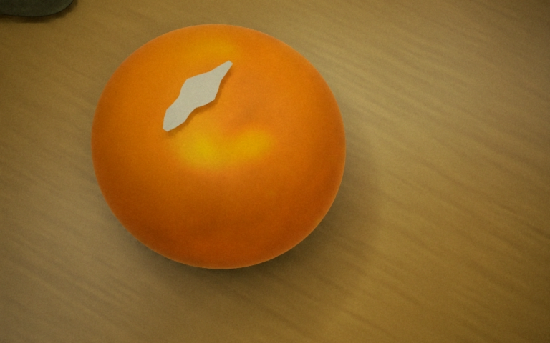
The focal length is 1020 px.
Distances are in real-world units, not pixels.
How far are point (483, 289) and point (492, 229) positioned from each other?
2.1 cm

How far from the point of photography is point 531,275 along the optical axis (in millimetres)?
317

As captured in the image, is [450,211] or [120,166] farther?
[450,211]

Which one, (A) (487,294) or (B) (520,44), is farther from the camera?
(B) (520,44)

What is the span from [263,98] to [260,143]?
0.043 feet

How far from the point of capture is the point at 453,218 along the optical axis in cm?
32.6

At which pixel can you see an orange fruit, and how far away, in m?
[230, 119], 0.271 m

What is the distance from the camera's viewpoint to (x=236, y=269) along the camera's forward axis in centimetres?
31.7

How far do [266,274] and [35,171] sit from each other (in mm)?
84

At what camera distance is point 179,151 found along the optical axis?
0.885ft

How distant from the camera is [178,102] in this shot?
27.1cm

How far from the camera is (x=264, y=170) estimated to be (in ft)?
0.888

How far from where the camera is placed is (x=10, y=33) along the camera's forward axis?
35.7 cm

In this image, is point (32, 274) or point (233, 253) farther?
point (32, 274)

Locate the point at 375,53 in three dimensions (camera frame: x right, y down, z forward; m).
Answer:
(0.035, -0.041, 0.354)

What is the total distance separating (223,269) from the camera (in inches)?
12.48

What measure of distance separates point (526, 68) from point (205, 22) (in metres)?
0.113

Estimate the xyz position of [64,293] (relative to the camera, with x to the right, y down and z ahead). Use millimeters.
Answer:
(-65, 38, 313)
